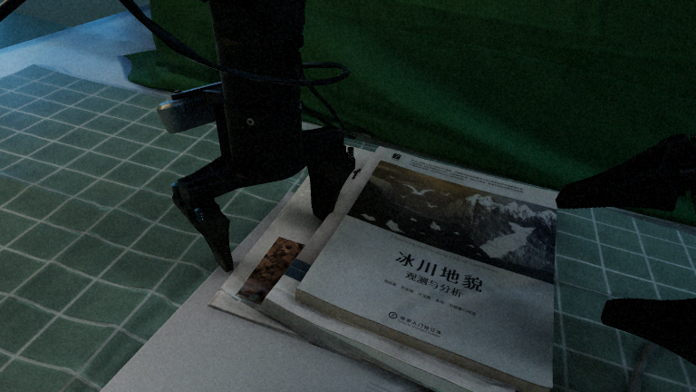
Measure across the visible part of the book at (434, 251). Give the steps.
Real size ≈ 18.6 cm
Endpoints: (345, 216), (553, 298)
Size in pixels = sqrt((553 - 345)^2 + (298 - 216)^2) = 224 px
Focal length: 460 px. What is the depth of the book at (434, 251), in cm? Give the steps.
Distance from the camera = focal length * real size / size in pixels = 460 * 18.6 / 224 = 38.2 cm
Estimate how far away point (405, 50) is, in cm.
56.0
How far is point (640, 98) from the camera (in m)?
0.496
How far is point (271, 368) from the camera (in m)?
0.326
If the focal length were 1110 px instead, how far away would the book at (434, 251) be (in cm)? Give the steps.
Distance from the camera = focal length * real size / size in pixels = 1110 * 18.6 / 224 = 92.2 cm
